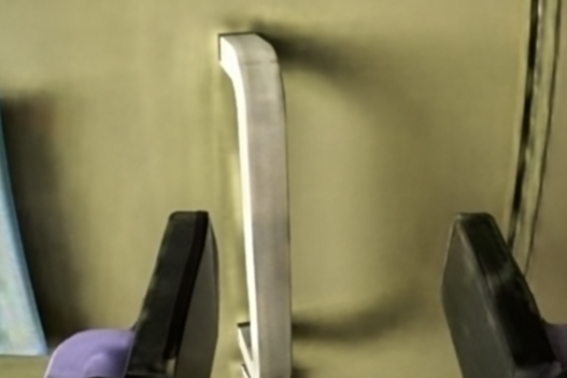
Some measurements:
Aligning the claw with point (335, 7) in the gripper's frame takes 0 cm right and 3 cm up.
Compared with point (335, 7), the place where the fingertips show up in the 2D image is lower.
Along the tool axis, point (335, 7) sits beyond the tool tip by 6 cm.
